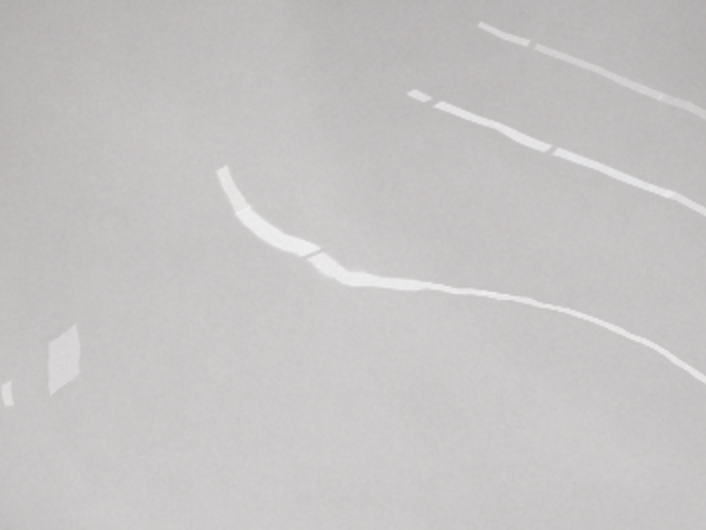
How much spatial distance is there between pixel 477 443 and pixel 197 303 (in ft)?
0.10

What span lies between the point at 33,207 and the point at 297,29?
0.03 metres

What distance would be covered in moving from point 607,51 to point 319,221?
3.2 centimetres

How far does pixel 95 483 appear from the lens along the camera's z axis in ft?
0.50

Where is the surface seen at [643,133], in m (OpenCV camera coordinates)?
(0.028, -0.013, 0.177)

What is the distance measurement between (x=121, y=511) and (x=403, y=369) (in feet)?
0.10

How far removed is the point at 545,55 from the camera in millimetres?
179

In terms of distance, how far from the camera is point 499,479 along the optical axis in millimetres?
158

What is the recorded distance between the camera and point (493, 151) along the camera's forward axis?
0.18 meters

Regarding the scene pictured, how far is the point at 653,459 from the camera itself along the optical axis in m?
0.16

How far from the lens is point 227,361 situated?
6.53 inches

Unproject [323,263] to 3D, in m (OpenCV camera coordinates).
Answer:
(-0.003, 0.000, 0.174)

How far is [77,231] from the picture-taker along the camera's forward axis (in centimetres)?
16.6

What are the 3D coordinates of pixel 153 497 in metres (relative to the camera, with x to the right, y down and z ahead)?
(-0.017, 0.019, 0.153)

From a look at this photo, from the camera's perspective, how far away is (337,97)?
0.587 ft

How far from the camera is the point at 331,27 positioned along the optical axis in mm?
178
